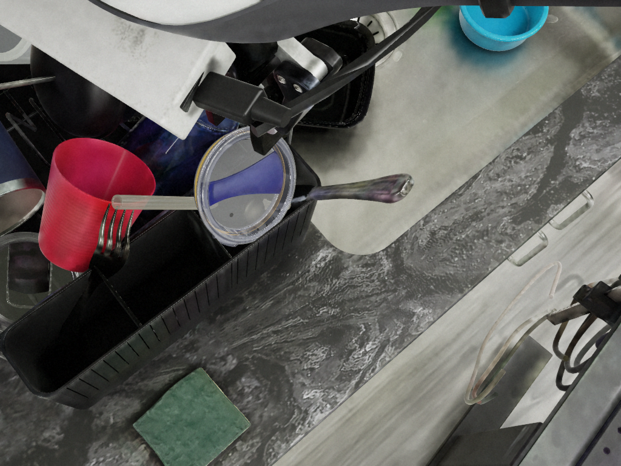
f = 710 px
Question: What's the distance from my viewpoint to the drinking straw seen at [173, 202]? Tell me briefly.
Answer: Around 515 mm.

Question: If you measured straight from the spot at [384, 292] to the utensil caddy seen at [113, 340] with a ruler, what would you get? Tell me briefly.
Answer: Approximately 259 mm.

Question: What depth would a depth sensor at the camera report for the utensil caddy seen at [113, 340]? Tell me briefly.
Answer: The camera is 606 mm from the utensil caddy seen at [113, 340].

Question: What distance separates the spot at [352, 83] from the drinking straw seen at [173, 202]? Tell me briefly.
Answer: Just about 477 mm.

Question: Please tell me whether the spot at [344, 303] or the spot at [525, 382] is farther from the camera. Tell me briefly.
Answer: I think the spot at [525, 382].

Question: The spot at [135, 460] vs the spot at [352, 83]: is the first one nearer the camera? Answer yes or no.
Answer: yes

